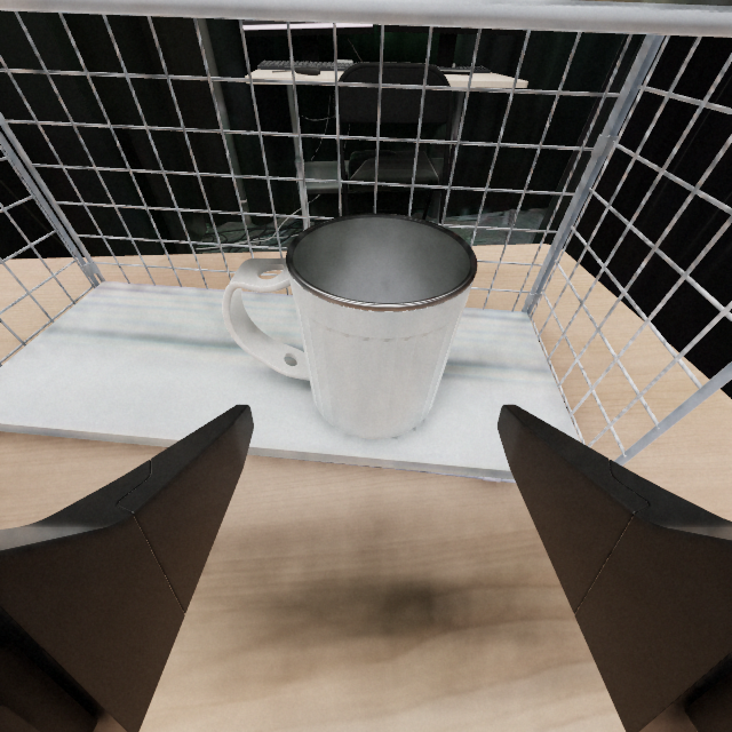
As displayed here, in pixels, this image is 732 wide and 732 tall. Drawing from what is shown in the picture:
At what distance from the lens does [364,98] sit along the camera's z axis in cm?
114.2

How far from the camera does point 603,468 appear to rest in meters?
0.07

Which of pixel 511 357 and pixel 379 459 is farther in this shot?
pixel 511 357

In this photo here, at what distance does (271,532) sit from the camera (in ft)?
0.56

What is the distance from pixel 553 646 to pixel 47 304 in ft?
1.49

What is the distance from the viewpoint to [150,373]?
226 millimetres

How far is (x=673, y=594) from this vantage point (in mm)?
56

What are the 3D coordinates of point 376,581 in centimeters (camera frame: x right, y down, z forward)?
(0.5, 10.4, 15.7)

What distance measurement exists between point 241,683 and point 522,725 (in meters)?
0.11

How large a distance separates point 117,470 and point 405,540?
0.566ft

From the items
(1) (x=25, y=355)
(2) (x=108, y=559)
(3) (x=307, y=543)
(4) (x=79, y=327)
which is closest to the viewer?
(2) (x=108, y=559)

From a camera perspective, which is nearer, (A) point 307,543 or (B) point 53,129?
(A) point 307,543

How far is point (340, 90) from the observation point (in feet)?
3.70

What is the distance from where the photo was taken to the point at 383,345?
0.13 m

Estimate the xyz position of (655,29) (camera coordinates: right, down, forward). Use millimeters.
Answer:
(56, -65, 63)

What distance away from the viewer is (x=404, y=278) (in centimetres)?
19.5

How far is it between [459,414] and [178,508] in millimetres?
168
